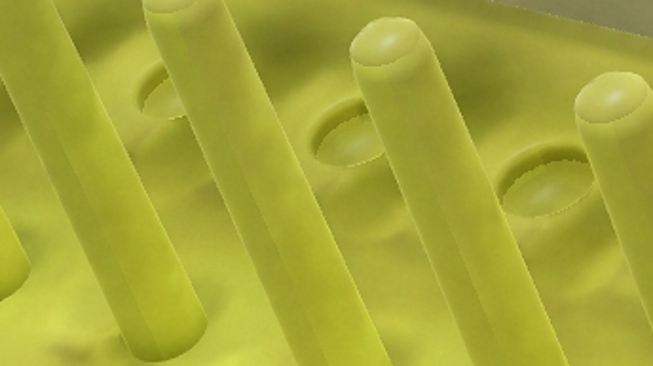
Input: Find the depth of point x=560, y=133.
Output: 23.4 inches
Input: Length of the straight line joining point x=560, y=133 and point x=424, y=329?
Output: 1.4 inches
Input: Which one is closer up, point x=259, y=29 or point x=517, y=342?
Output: Point x=517, y=342
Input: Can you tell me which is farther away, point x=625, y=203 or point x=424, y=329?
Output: Point x=424, y=329
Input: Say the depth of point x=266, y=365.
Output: 22.8 inches
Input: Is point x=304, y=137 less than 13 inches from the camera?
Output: No
